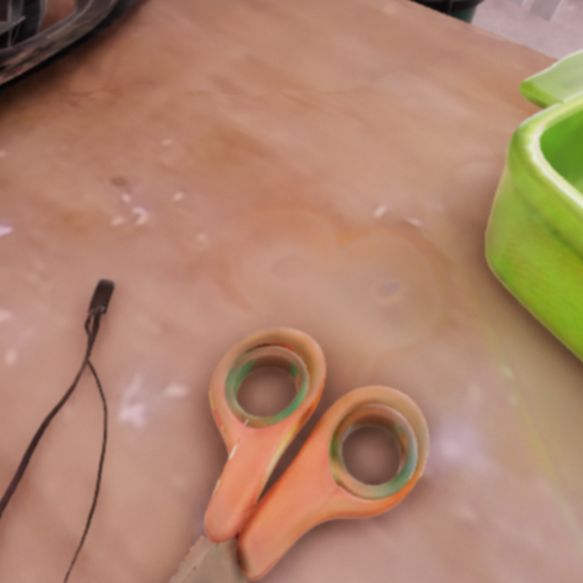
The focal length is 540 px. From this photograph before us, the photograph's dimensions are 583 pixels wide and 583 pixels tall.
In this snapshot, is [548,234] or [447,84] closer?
[548,234]

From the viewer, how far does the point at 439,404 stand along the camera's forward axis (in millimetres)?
159

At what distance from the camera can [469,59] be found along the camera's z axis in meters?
0.281

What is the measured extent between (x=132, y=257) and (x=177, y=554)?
0.102 metres

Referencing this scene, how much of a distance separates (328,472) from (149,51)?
0.222 metres

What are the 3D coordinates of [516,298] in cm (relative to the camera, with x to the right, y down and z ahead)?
(7.7, 0.3, 18.6)

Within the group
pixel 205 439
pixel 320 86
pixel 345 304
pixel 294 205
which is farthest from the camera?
pixel 320 86

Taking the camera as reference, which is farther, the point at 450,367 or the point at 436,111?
the point at 436,111

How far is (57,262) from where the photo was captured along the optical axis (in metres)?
0.185

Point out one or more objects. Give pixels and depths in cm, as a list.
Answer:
- orange scissors (227, 567): 12.0 cm

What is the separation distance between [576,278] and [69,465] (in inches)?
5.95

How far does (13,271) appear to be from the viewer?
0.594 feet

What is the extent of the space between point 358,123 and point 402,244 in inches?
2.82

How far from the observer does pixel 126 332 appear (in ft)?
0.552

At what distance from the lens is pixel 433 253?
19.7cm

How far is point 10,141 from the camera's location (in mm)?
223

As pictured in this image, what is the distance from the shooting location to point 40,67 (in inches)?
9.50

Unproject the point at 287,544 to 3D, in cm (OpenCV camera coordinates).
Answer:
(-0.1, 6.1, 12.2)
